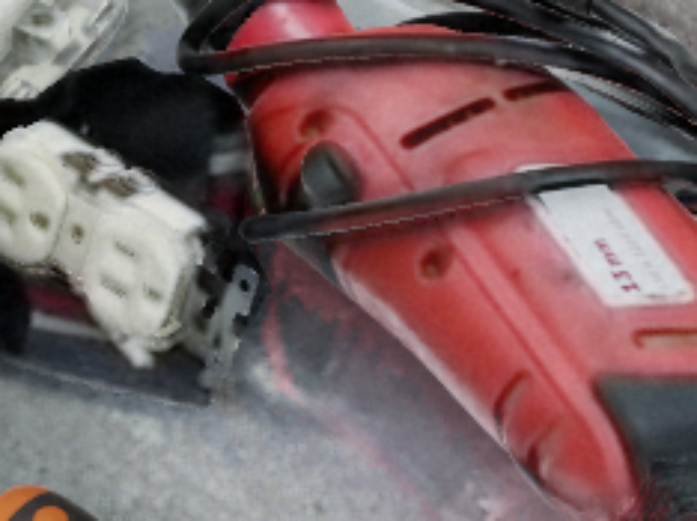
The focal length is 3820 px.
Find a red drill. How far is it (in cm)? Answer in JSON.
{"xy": [427, 144], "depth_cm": 102.3}
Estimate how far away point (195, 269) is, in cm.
102.4
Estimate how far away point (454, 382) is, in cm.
101.7
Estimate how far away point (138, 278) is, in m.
1.027
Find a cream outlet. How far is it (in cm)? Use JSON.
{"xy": [34, 177], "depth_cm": 103.7}
